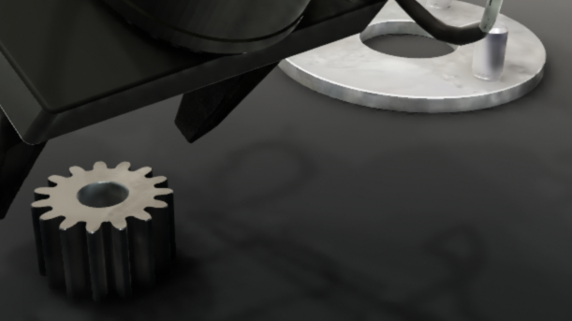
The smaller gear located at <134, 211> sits 27.8cm from the camera.
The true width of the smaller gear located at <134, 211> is 4.2cm.
